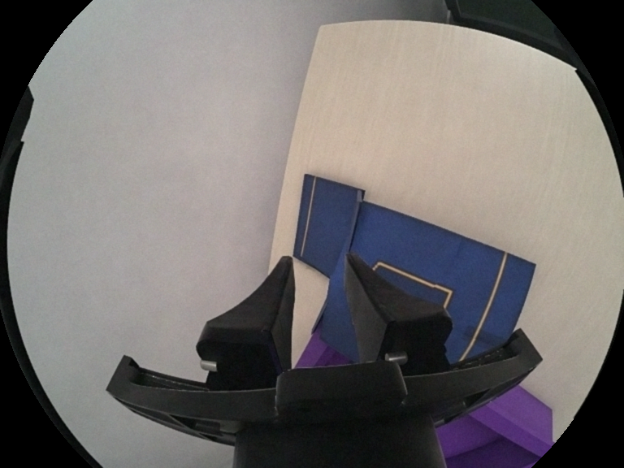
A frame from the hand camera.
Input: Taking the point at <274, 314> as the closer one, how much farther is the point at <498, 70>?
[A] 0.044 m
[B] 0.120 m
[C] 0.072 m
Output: A
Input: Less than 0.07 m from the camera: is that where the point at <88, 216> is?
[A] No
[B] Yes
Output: A
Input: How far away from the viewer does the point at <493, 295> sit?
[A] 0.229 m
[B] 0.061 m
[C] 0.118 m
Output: C
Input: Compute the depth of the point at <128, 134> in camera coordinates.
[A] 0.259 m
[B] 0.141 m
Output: B
